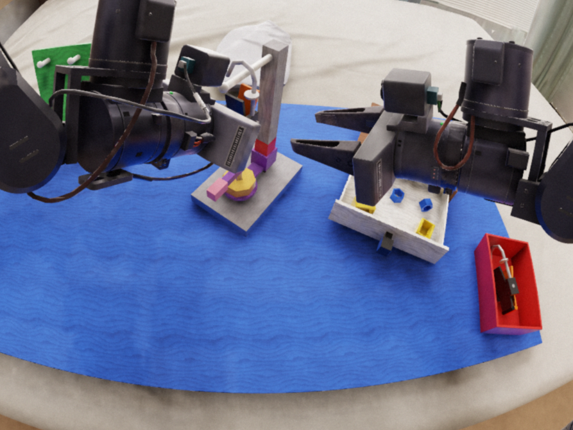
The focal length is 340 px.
Let me check the distance from point (572, 324) to the stand located at (257, 204). Report lengths in centimetres.
Answer: 63.9 cm
What is the depth value of the stand located at (257, 204) (centimetres)?
Answer: 47.2 cm
Tell me the distance from the viewpoint to point (502, 314). Report lengths in centimetres.
Answer: 42.5 cm
Which is the closer of the two, point (572, 324) or point (251, 17)?
Answer: point (572, 324)
how far is it point (43, 9) to point (20, 18)
Report lengths in centimetres.
Answer: 23.7 cm
Depth order question: does point (446, 161) come after point (43, 9) going away from the camera?
Answer: no
Is point (525, 376) or is point (20, 18) the farther one from the camera?
Answer: point (20, 18)
